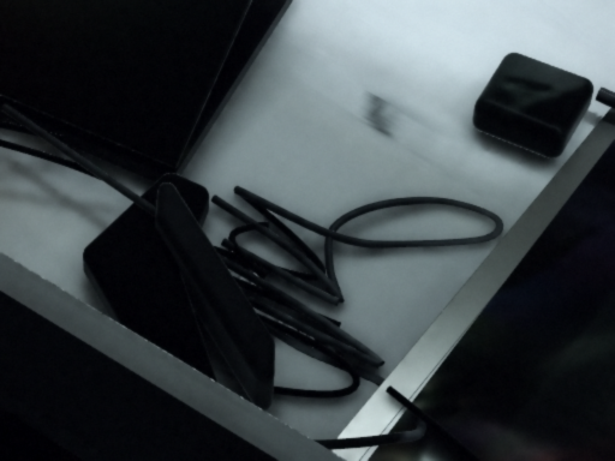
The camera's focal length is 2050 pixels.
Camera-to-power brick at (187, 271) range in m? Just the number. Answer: 1.25
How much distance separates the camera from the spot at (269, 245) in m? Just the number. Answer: 1.31
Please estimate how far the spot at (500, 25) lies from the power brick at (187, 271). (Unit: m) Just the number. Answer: 0.34
